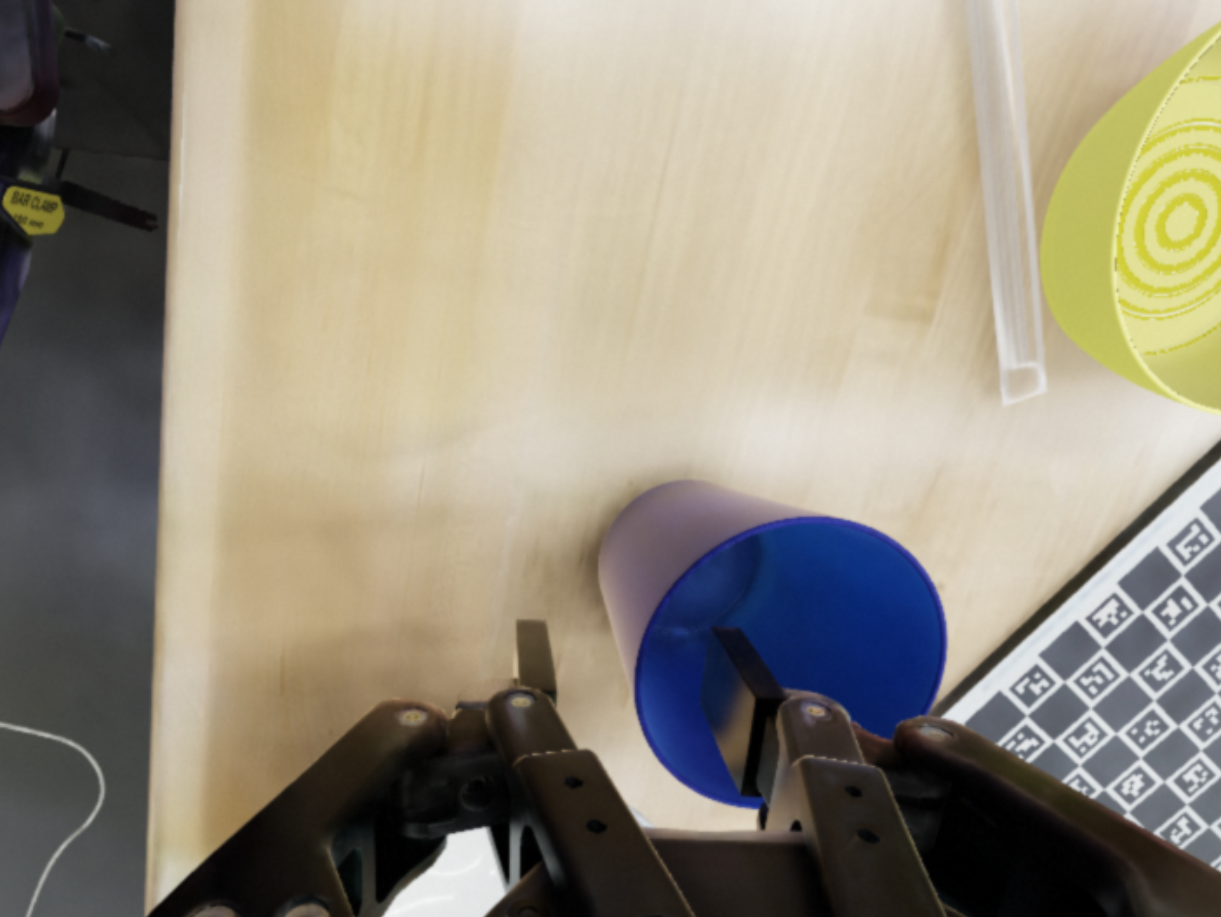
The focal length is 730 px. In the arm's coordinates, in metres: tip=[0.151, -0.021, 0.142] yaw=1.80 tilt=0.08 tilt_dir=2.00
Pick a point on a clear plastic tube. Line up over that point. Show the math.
Clear plastic tube: at (994, 86)
Where the gripper would land: (560, 544)
Error right in the image ≈ 0.127 m
Error up in the image ≈ 0.154 m
Image right, in the arm's axes = (cos(yaw), sin(yaw)) = (cos(1.80), sin(1.80)) = (-0.227, 0.974)
Image up, in the arm's axes = (-sin(yaw), cos(yaw)) = (-0.974, -0.227)
Move = error right × image right + error up × image up = 0.127 × (-0.227, 0.974) + 0.154 × (-0.974, -0.227) = (-0.179, 0.089) m
Goal = tip + move = (0.151, -0.021) + (-0.179, 0.089) = (-0.028, 0.068) m
Distance to move = √((-0.179)² + 0.089²) = 0.200 m
Lined up to begin with (within 0.02 m)? 0.200 ≥ 0.02, so no
